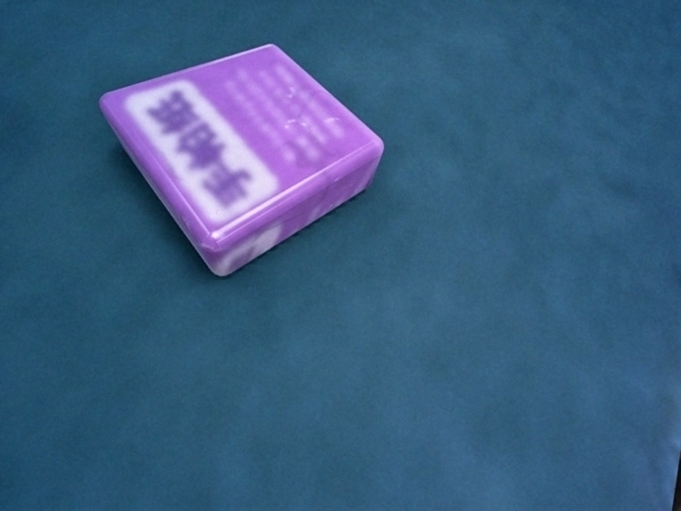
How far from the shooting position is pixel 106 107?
0.379ft

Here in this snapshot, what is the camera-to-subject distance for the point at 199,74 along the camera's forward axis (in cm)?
12.5

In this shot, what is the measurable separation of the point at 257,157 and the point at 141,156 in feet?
0.111

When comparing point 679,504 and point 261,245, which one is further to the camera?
point 679,504

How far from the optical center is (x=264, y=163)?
4.50 inches

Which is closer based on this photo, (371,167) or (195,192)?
(195,192)

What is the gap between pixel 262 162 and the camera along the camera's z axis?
0.114 meters

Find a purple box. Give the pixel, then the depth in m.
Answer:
(258, 184), 0.111 m

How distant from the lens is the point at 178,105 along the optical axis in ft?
0.389

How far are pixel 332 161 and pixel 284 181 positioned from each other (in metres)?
0.017

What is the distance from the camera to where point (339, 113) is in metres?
0.127

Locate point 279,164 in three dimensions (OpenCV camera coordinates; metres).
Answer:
(-0.019, -0.028, 0.115)

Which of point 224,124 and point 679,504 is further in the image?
point 679,504

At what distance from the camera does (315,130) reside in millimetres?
122

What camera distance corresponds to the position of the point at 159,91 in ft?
0.392

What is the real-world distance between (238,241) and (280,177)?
0.023 m

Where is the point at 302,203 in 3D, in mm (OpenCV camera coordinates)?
(-12, -16, 117)
